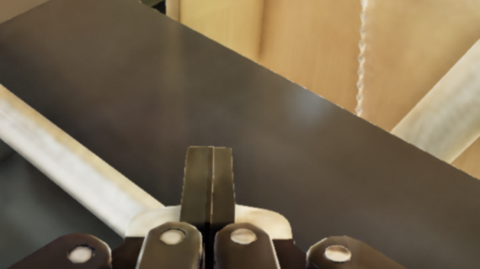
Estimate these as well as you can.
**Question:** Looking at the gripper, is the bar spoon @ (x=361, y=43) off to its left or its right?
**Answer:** right

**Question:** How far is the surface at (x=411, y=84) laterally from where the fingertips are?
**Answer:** About 12.2 cm to the right.

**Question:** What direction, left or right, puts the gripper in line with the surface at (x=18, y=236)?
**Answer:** My answer: left.

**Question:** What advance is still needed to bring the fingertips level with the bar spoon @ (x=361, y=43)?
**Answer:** Roughly 21.0 cm ahead of the tips.

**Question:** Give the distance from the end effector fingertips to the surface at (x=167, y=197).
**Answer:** Close to 5.4 cm.

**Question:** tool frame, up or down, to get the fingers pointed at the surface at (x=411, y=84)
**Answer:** To aim directly at the surface at (x=411, y=84), the end effector must shift, in its own frame, down.

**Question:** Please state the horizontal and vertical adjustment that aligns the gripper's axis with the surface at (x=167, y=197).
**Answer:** The in-plane displacement from the gripper axis to the surface at (x=167, y=197) amounts to 1.5 cm to the left and 3.2 cm down.

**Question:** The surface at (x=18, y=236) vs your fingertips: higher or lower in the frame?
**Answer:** The surface at (x=18, y=236) is lower in the frame.

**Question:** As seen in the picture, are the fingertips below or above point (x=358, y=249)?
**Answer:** In the picture, the fingertips are above point (x=358, y=249).

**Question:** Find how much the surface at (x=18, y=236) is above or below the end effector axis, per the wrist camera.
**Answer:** Estimate: 3.6 cm down.

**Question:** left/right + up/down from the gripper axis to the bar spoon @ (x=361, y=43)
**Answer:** Go 9.3 cm to the right and 3.3 cm down.

